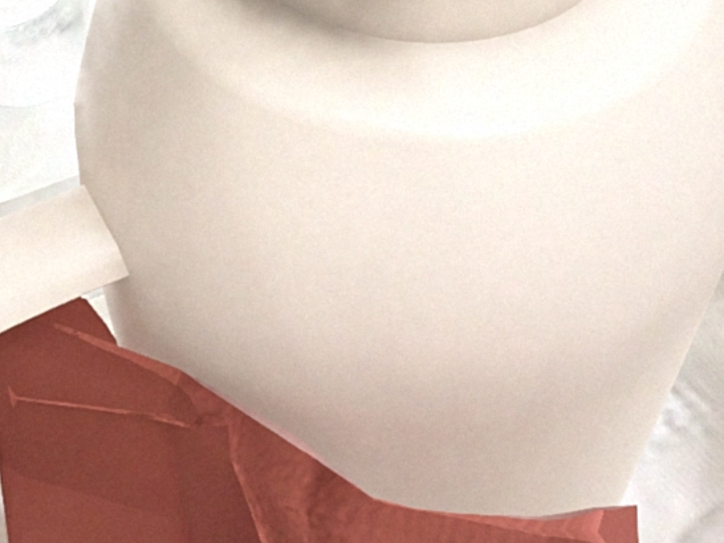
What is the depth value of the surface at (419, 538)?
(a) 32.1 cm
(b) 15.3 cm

b

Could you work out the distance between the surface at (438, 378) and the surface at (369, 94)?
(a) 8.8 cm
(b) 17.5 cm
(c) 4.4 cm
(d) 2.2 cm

c

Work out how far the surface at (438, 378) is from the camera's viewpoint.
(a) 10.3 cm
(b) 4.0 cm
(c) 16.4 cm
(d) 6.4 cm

c

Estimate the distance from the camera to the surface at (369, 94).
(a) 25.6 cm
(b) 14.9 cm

b

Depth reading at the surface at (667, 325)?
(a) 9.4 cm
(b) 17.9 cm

b

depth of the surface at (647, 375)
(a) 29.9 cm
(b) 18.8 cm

b

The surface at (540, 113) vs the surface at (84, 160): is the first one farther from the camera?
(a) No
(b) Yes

a

